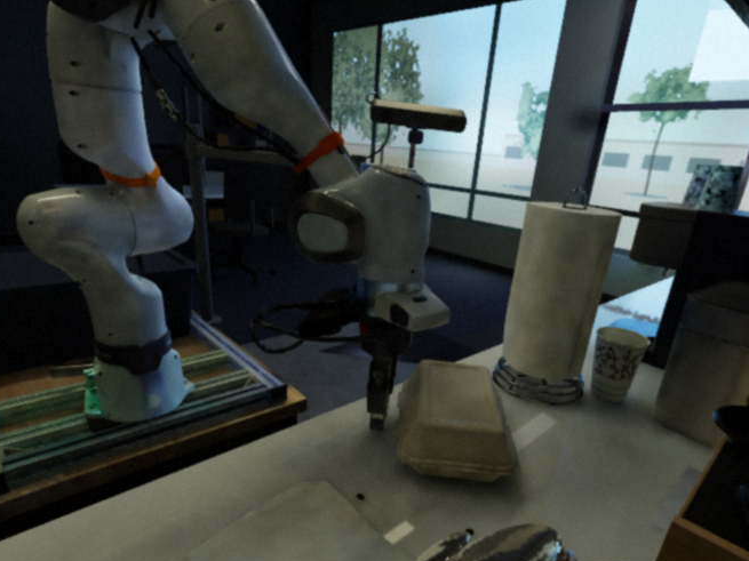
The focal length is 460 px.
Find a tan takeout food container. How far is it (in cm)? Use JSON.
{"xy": [470, 417], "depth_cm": 58.7}
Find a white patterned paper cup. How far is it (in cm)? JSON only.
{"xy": [612, 367], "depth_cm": 79.5}
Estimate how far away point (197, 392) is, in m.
0.929
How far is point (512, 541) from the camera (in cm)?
27.5
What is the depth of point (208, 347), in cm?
118.0
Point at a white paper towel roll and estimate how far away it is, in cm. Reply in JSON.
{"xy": [564, 304], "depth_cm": 72.9}
